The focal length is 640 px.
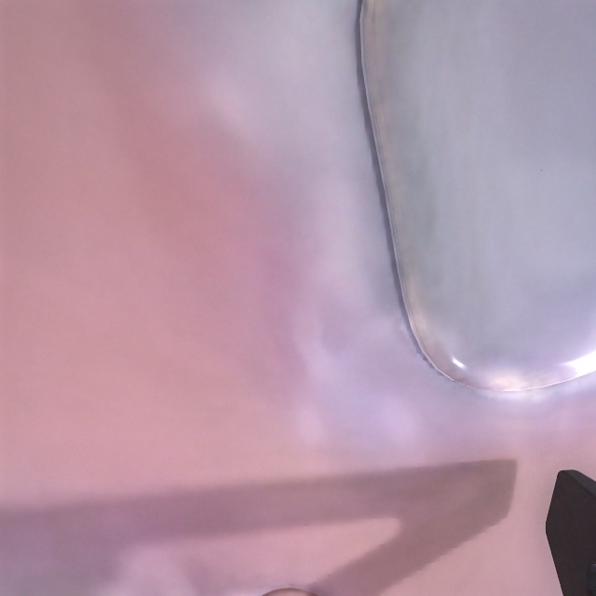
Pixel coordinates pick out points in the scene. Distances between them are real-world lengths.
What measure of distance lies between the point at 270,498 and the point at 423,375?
1.24 inches

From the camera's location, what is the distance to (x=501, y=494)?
11.5 centimetres

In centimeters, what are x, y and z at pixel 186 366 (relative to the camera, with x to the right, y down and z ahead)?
(-1.5, 1.0, 8.9)

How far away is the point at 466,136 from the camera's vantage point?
0.259 ft

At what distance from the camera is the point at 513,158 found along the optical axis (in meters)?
0.082

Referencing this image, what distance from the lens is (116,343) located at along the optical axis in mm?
85

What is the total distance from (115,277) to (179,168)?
0.054 feet

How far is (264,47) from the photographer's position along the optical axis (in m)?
0.073

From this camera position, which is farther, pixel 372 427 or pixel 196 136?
pixel 372 427

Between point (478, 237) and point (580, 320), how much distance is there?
0.078 ft

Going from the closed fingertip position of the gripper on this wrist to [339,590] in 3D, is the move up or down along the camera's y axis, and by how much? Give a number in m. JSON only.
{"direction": "down", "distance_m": 0.019}

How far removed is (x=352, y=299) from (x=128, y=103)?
3.9 cm

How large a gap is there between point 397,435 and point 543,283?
3.3 cm

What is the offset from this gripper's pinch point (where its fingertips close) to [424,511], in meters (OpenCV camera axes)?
(0.029, 0.003, 0.003)

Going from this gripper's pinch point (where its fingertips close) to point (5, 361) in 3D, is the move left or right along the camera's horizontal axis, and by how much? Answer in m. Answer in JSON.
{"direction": "left", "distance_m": 0.031}

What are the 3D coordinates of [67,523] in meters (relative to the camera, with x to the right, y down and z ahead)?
(-0.035, 0.034, 0.096)

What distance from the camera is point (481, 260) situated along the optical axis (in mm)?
87

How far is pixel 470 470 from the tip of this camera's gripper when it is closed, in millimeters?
37

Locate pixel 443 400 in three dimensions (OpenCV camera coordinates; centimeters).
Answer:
(2.3, 1.6, 10.2)

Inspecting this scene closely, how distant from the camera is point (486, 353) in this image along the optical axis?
0.313ft

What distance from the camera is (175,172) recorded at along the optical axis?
0.077 metres

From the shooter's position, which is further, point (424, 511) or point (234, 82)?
point (424, 511)

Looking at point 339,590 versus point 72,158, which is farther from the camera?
point 339,590

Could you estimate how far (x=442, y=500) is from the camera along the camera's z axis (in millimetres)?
112

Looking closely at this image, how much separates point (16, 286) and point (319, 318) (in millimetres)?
40
